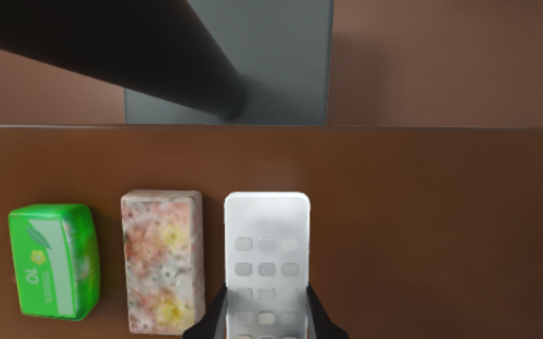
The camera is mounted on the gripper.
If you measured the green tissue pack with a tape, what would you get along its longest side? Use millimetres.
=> Tip to tip, the green tissue pack measures about 83 millimeters.
